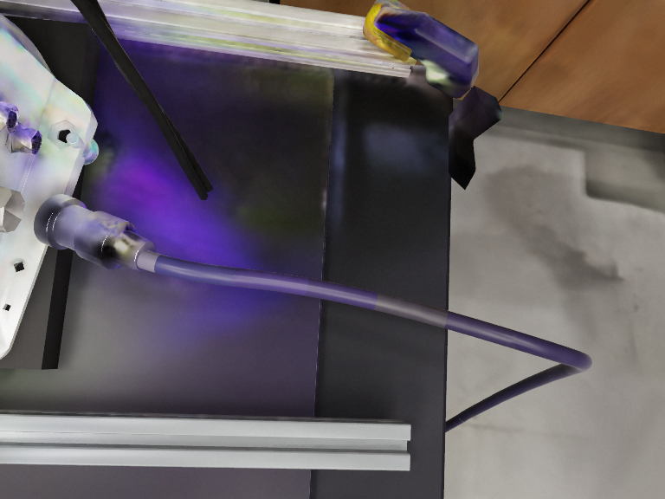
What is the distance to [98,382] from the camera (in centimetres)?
33.2

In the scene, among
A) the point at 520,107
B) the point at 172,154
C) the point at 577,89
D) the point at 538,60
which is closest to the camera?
the point at 172,154

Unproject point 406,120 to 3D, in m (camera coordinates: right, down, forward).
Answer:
(0.051, -0.089, 0.399)

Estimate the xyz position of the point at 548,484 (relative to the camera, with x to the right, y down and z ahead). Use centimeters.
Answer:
(44.7, 48.6, 119.7)

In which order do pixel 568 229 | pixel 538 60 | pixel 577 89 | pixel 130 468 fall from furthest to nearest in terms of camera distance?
pixel 568 229 > pixel 577 89 > pixel 538 60 > pixel 130 468

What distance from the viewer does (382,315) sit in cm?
37.1

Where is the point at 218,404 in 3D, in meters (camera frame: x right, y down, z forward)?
(-0.066, 0.090, 0.337)

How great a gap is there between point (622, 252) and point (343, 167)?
113.0 centimetres

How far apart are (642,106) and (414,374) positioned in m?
1.013

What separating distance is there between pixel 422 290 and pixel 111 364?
0.195 metres

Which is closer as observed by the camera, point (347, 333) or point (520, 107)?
point (347, 333)

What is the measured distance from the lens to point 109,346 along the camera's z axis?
1.103 feet

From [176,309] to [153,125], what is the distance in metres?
0.117

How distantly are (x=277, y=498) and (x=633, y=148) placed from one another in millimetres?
1325

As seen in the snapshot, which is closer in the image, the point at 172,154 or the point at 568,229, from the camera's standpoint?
the point at 172,154

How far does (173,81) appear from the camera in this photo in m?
0.371

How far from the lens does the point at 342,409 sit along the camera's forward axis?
0.357 meters

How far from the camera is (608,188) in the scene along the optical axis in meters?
1.336

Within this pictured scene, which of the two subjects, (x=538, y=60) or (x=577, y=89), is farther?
(x=577, y=89)

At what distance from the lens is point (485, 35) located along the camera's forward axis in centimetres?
96.8

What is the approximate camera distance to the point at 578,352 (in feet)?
1.024

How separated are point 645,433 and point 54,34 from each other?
1331 mm

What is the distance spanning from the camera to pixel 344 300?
0.979 feet
